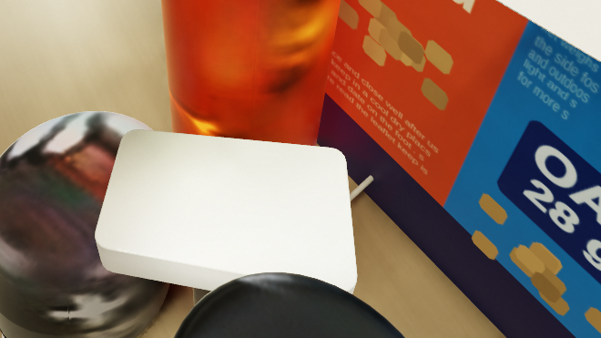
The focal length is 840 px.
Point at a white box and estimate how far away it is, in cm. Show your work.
Location: (299, 198)
Endpoints: (103, 202), (352, 226)
Size in the image = √((352 − 103)² + (226 − 202)²) = 250 px
Actual size ≈ 10.2 cm
Distance = focal length × actual size ÷ size in the image = 840 × 10.2 ÷ 250 = 34.3 cm
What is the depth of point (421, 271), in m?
0.476
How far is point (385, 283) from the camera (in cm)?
47.1
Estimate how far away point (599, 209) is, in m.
0.340
